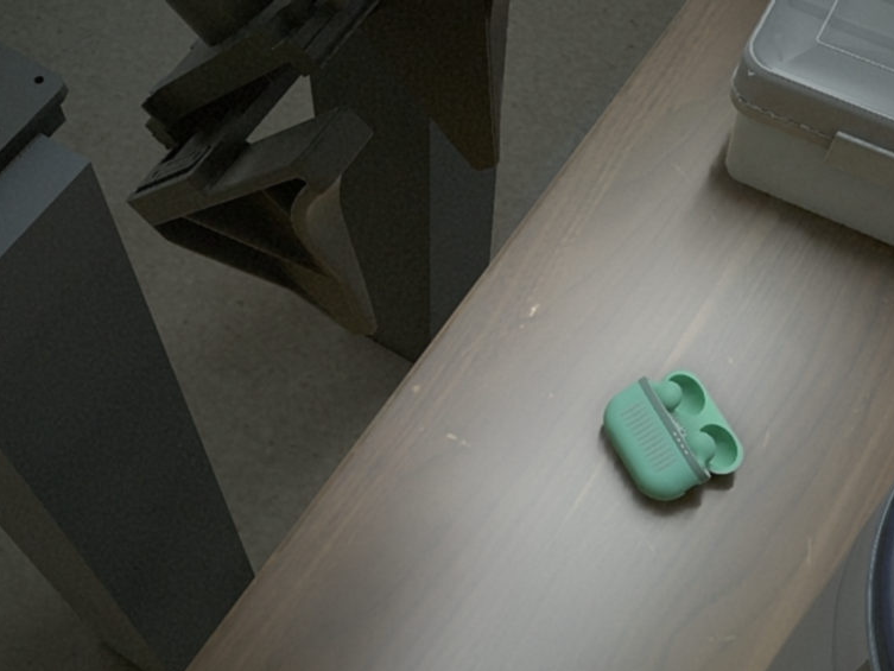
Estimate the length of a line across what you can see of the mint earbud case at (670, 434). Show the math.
Real size ≈ 5.8 cm
Edges: (638, 380), (700, 483)
Size in the image = sqrt((700 - 638)^2 + (483 - 380)^2) = 120 px
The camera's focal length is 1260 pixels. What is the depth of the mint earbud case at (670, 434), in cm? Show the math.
Distance from the camera = focal length * real size / size in the image = 1260 * 5.8 / 120 = 60.9 cm
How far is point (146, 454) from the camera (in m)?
0.988
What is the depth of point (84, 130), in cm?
182.4
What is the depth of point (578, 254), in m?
0.687
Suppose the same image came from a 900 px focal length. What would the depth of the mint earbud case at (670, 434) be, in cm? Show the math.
Distance from the camera = focal length * real size / size in the image = 900 * 5.8 / 120 = 43.5 cm
